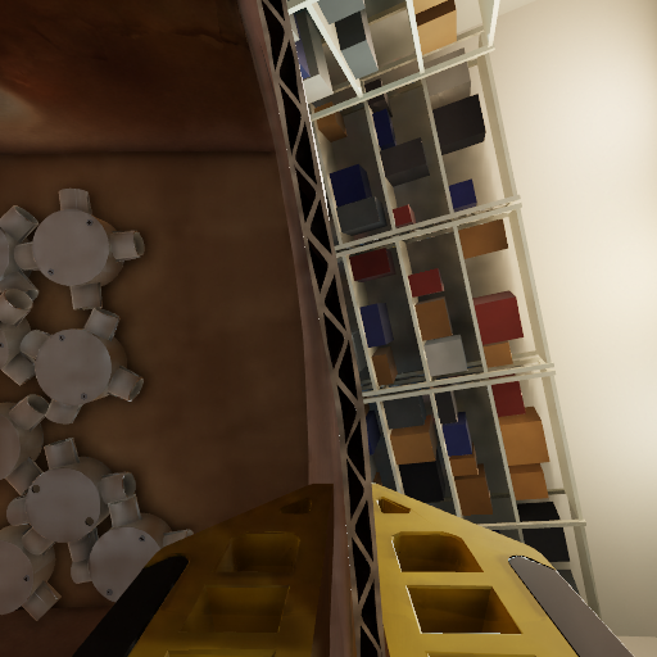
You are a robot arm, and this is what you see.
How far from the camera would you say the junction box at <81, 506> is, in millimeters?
342 mm

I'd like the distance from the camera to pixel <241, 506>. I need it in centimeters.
37 cm

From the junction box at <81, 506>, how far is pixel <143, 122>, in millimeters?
310 mm

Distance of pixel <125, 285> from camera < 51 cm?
yes

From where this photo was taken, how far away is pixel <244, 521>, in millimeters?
71 mm

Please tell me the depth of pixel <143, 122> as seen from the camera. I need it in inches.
12 in

